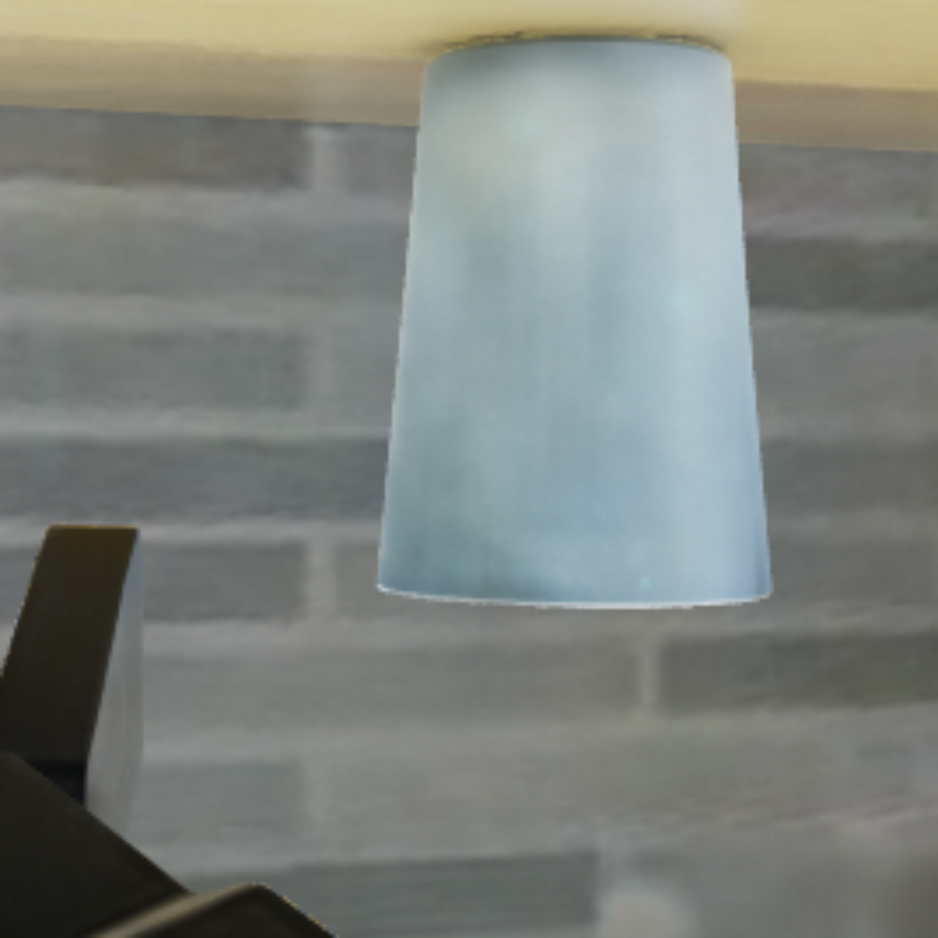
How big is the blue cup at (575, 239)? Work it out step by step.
Actual span ≈ 6.5 cm
Endpoints: (575, 35), (575, 605)
Apparent span = 605 − 35 = 570 px
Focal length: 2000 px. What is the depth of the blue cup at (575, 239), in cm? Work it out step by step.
Distance from the camera = focal length × actual span / apparent span = 2000 × 6.5 / 570 = 22.8 cm
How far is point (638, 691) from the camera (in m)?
0.33
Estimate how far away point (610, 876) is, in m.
0.33
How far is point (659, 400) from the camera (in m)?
0.23
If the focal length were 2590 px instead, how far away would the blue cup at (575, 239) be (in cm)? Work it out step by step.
Distance from the camera = focal length × actual span / apparent span = 2590 × 6.5 / 570 = 29.5 cm
